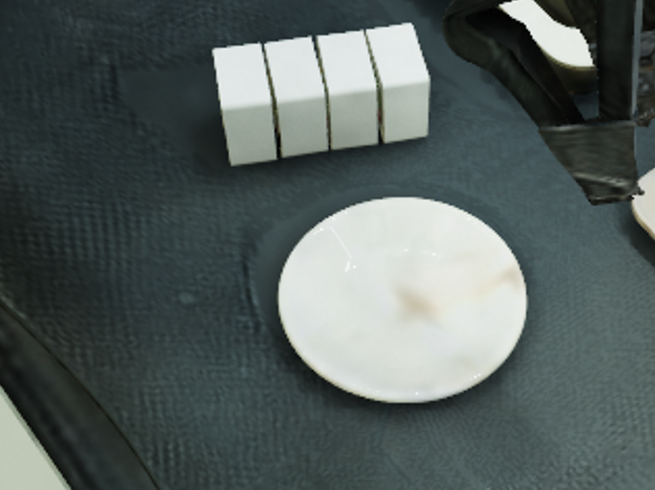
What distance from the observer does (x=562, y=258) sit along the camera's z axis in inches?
21.99

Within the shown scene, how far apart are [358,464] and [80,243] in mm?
160

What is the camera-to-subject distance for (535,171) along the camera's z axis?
58.8 cm

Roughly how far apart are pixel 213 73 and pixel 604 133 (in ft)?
0.983

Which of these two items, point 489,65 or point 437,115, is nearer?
point 489,65

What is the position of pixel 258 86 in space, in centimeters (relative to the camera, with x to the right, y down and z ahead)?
(-2.9, -6.8, 57.2)

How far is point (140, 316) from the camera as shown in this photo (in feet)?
1.803

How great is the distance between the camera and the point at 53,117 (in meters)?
0.620

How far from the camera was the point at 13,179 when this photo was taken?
59.8cm

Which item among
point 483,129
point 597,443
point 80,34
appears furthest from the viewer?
point 80,34

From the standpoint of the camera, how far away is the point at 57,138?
61.2 cm

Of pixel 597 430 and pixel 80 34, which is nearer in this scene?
pixel 597 430

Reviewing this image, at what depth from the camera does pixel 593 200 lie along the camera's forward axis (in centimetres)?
39.1

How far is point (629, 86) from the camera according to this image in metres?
0.353

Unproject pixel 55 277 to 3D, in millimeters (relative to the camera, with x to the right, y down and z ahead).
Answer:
(-114, 14, 564)

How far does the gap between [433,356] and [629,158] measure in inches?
6.89

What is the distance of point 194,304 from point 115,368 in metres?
0.043
